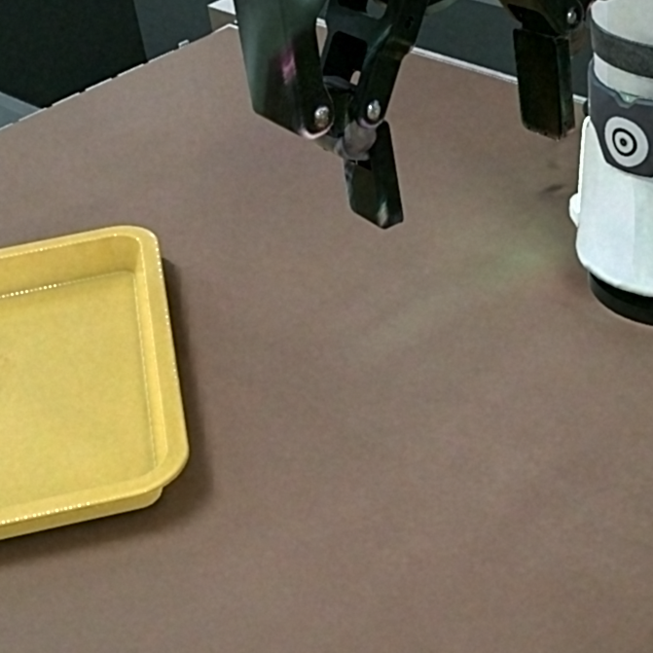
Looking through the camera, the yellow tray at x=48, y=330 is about 1.07 m away.
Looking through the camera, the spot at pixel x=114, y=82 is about 1.44 m away.
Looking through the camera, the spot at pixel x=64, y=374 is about 1.02 m away.
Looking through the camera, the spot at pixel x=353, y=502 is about 0.86 m away.
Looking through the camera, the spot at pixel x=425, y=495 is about 0.86 m away.
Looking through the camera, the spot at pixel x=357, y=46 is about 0.46 m away.
